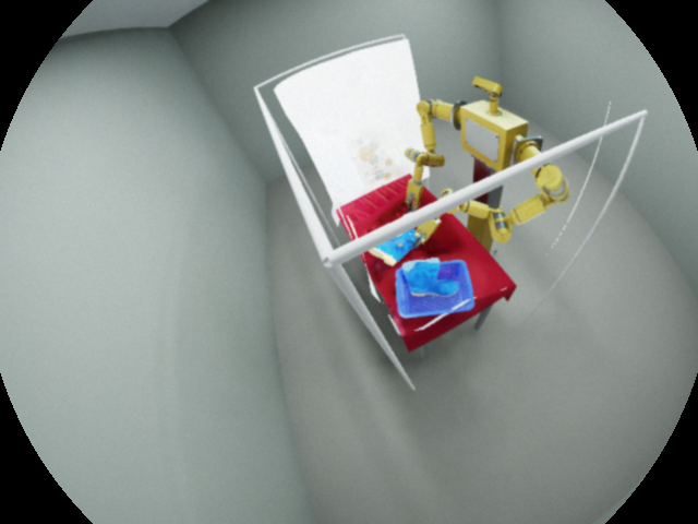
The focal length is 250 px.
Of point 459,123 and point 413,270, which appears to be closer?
point 413,270

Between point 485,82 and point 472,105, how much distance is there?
22.1cm

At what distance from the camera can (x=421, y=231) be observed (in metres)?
1.262

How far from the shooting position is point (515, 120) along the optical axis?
840 millimetres

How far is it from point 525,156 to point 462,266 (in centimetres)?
59.4

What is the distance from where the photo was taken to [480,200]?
1.325 m

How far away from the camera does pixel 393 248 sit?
1.353 meters

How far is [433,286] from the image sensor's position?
3.720 ft

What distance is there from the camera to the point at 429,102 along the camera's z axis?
47.38 inches

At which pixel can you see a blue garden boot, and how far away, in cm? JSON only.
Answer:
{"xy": [416, 276], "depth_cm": 109.5}

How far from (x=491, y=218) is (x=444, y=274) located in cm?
36.8

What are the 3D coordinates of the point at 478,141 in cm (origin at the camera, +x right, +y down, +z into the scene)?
(63.7, -59.4, 103.3)

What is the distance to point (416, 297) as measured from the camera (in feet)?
4.007

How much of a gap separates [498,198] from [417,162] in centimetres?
56.9

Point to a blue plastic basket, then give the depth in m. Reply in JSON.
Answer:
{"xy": [399, 293], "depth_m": 1.151}

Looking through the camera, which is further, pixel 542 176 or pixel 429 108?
pixel 429 108

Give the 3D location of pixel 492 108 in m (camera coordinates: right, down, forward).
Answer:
(0.657, -0.702, 0.876)

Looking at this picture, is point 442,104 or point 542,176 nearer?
point 542,176

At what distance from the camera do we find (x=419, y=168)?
1.215m
